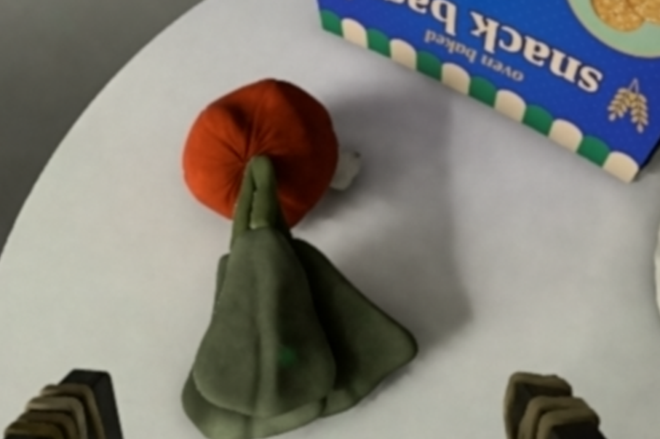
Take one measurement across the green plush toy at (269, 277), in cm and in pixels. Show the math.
Actual span ≈ 15.8 cm
Edge pixels: (216, 99), (313, 421)
Span in pixels = √((313 − 216)² + (421 − 99)²) = 336 px
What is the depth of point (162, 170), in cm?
31.0
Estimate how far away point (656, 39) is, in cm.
20.1
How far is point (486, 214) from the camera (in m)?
0.288
